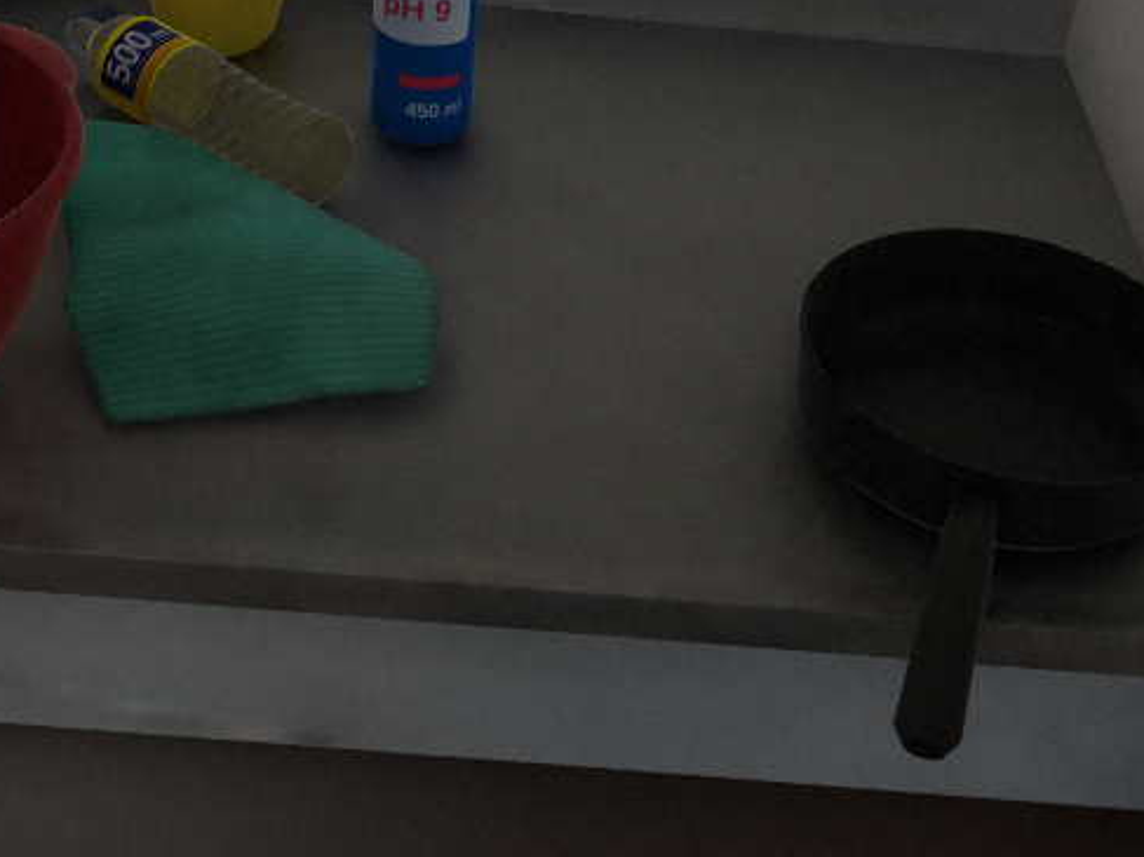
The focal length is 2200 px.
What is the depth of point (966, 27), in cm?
151.0
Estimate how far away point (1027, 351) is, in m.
1.215
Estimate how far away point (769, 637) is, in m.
1.031
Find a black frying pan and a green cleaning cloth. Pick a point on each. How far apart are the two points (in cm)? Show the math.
Black frying pan: pixel (1124, 390), depth ~ 118.9 cm
Green cleaning cloth: pixel (297, 315), depth ~ 113.2 cm
Difference across the image ~ 44.2 cm
Depth difference = 118.9 - 113.2 = 5.7 cm
Distance = sqrt(difference across the image**2 + depth difference**2) = sqrt(44.2**2 + 5.7**2) = 44.6 cm
